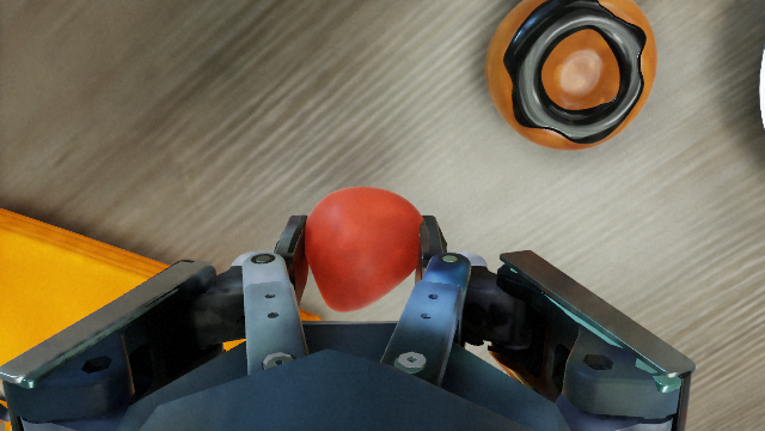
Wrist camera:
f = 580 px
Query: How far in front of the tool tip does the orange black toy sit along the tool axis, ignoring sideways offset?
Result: 19mm
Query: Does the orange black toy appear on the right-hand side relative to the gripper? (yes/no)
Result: yes
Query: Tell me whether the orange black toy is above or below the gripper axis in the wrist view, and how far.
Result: up 53mm
